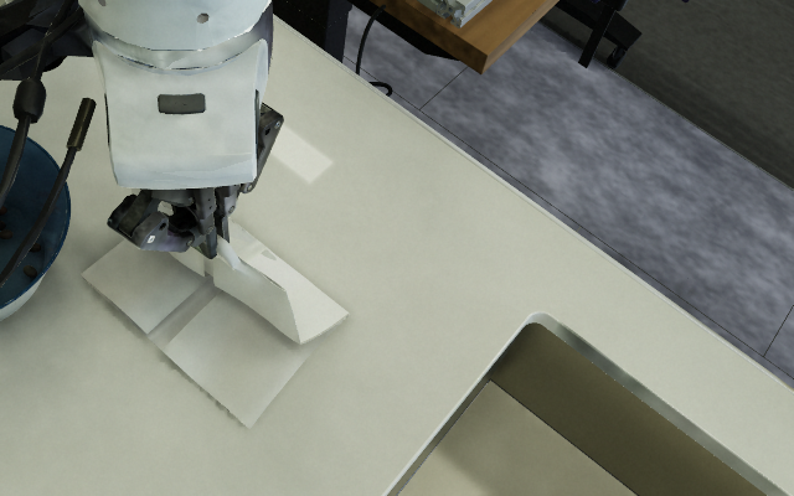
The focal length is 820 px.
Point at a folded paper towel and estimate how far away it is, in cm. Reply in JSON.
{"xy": [237, 346], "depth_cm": 62.2}
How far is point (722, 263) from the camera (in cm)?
181.3
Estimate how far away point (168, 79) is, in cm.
37.0
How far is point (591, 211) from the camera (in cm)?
183.2
